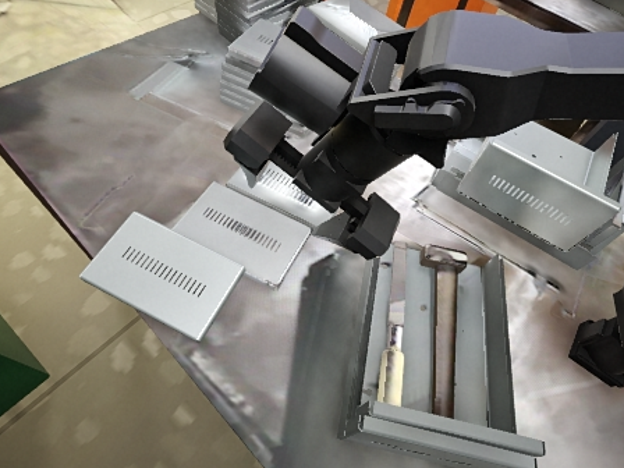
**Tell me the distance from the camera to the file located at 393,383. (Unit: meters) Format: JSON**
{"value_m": 0.456}

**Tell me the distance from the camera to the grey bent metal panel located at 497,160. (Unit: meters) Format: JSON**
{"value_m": 0.496}

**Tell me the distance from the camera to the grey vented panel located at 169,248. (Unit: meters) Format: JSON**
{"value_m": 0.518}

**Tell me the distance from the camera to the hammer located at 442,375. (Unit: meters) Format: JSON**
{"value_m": 0.471}

